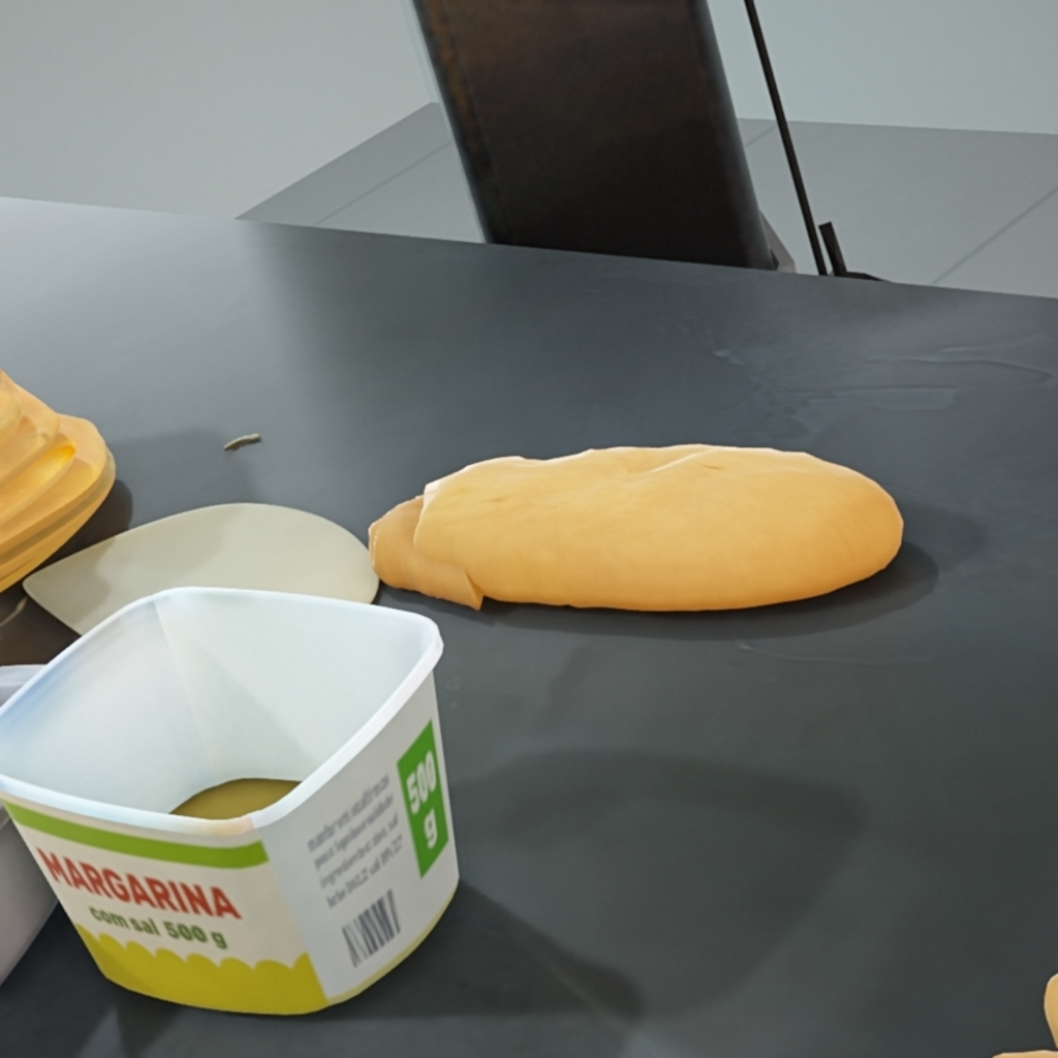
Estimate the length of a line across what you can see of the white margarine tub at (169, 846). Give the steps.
True size ≈ 11.6 cm
Opposite edges: (229, 588), (229, 1010)
Apparent size = 1010 - 588 = 422 px
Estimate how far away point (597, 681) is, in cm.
77.9
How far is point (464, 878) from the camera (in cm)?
70.7
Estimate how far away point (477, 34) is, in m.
1.123
